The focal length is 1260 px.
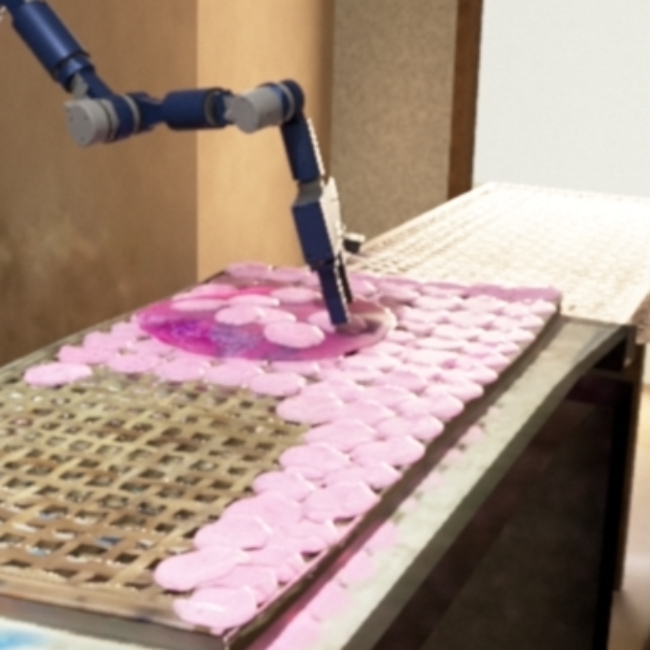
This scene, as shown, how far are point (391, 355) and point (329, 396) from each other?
0.213m

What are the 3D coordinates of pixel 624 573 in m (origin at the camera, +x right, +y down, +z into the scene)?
(0.750, 0.624, 3.136)

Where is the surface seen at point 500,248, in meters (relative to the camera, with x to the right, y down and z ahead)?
(0.377, -0.164, 2.691)

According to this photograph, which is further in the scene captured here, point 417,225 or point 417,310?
point 417,225

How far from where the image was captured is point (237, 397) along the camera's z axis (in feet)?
5.183

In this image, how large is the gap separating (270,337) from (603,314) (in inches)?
28.57

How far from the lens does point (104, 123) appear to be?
1801mm

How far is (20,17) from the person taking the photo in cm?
187.3

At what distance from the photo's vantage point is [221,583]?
1.095 meters

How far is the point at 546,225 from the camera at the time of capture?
2.958 meters

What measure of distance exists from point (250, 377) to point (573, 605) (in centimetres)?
71.3

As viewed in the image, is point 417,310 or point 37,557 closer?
point 37,557

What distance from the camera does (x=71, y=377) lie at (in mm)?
1628

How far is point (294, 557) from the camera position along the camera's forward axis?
1.149m

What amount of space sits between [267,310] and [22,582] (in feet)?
2.652

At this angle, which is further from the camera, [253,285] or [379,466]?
[253,285]

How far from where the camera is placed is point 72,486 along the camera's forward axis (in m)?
1.331

